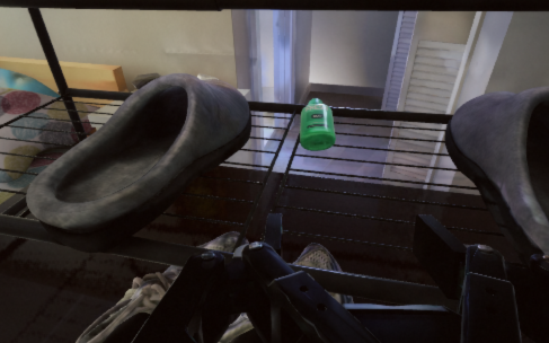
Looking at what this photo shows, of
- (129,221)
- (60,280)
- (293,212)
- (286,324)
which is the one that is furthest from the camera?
(293,212)

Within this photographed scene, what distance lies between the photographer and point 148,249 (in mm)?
238

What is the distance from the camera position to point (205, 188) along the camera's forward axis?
1.794 feet

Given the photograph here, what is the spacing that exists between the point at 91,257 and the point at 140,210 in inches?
9.70

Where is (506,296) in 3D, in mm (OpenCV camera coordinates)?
(63, 34, 88)

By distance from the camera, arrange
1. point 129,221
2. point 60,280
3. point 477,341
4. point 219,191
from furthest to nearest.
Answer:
point 219,191 → point 60,280 → point 129,221 → point 477,341

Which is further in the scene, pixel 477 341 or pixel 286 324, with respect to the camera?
pixel 286 324

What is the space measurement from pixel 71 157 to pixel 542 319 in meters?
0.30

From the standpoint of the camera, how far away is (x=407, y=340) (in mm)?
81

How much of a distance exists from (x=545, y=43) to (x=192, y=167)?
3.882 feet

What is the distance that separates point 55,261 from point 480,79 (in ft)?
4.30

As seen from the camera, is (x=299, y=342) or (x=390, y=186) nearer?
(x=299, y=342)

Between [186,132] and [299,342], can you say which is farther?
[186,132]

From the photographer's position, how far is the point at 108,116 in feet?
3.50

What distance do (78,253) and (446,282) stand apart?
453 millimetres

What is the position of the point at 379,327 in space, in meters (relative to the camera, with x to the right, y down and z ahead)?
(0.028, 0.041, 0.085)

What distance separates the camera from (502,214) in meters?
0.24

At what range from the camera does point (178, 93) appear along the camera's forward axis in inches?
13.71

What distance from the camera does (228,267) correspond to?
120mm

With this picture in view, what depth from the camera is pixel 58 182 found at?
245 millimetres

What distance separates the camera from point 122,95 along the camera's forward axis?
1.673ft

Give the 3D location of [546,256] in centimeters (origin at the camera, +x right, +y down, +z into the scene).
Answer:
(9.3, 2.9, 11.1)
